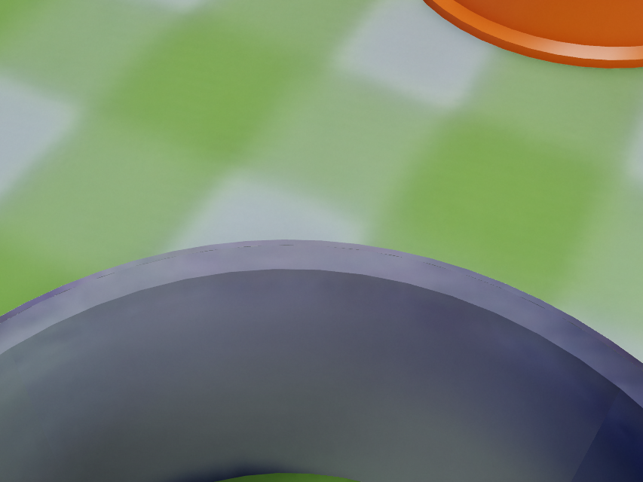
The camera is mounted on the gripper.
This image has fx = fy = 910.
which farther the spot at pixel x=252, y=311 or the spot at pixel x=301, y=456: spot at pixel x=301, y=456
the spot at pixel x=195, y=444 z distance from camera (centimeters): 10.9
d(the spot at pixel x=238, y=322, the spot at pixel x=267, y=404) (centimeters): 1.7
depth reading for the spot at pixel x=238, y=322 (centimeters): 9.3
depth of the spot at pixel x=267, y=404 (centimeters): 10.6
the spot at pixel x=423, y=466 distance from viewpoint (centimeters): 11.0
